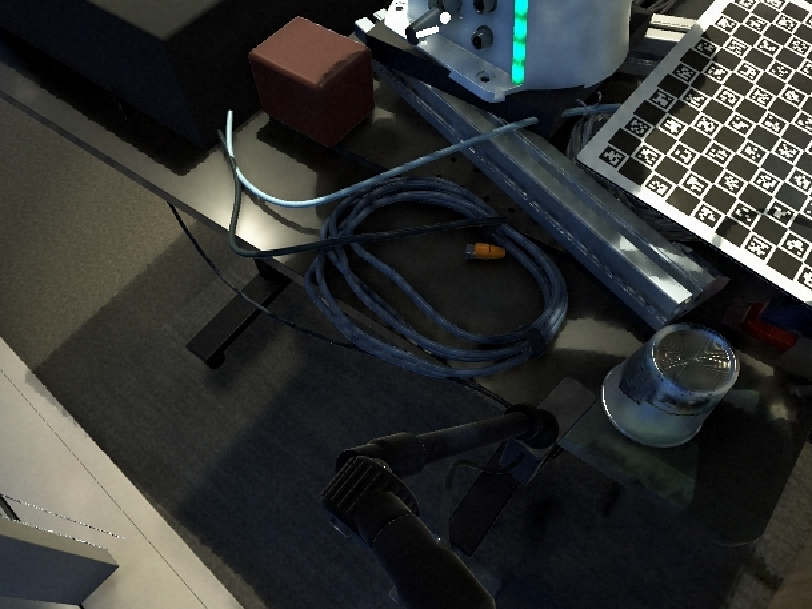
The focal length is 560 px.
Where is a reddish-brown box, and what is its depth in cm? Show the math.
Location: (311, 59)
Edges: (256, 47), (372, 110)
Size in pixels = sqrt((372 - 256)**2 + (110 - 47)**2) = 132 px
Real size ~ 12.1 cm
Depth = focal length * real size / size in pixels = 560 * 12.1 / 132 = 51.3 cm
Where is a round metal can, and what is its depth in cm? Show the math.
Location: (667, 389)
Edges: (622, 433), (721, 335)
Size in pixels = sqrt((721 - 622)**2 + (433 - 335)**2) = 139 px
Real size ~ 9.2 cm
Depth = focal length * real size / size in pixels = 560 * 9.2 / 139 = 37.1 cm
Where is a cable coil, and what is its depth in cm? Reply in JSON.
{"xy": [446, 195], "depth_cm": 49.2}
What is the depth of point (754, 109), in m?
0.45
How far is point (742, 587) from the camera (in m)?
1.06
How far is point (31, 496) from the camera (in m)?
1.25
